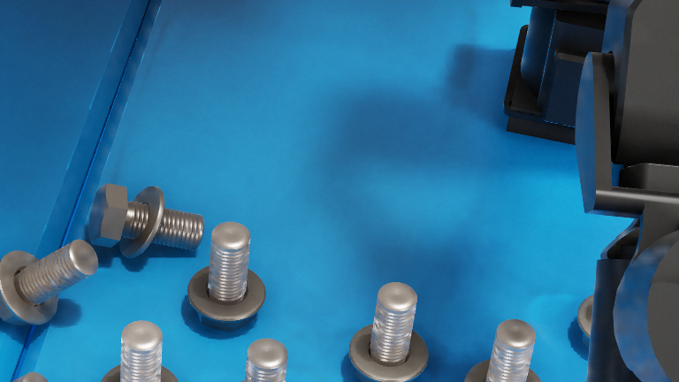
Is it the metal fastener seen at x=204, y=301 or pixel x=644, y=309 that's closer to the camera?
Pixel x=644, y=309, I think.
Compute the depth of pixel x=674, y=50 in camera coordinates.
Roughly 67.9 centimetres.
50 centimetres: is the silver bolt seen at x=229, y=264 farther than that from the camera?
Yep
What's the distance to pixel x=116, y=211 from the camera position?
Roughly 90.6 centimetres.
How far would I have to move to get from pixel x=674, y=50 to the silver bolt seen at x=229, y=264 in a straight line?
~26.2 centimetres
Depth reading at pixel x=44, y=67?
I'd estimate 101.1 centimetres.
